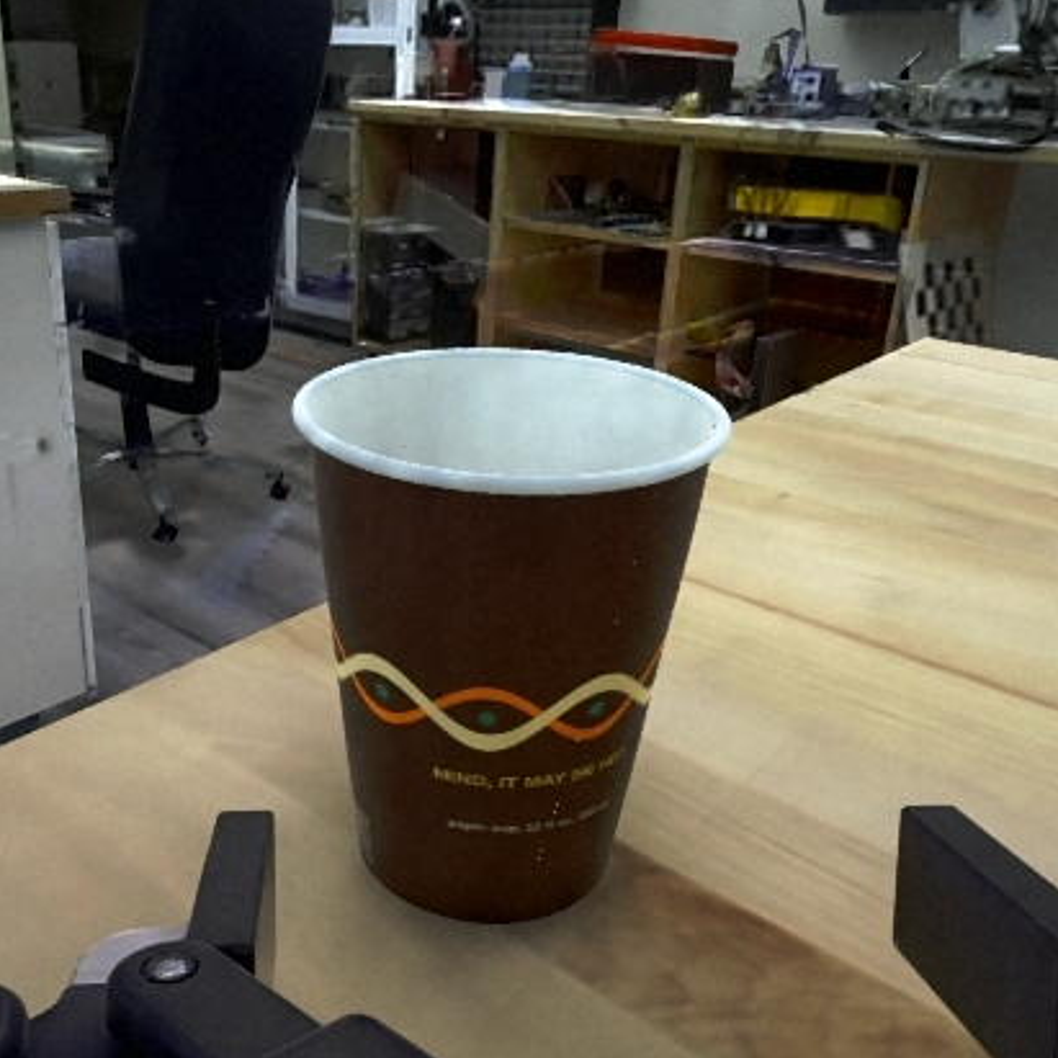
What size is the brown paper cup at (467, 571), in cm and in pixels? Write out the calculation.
Actual size: about 12.7 cm
Opposite edges: (378, 882), (532, 350)
Size in pixels = sqrt((532 - 378)^2 + (882 - 350)^2) = 554 px
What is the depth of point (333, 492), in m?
0.212
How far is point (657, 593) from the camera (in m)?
0.213
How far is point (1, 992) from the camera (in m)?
0.103
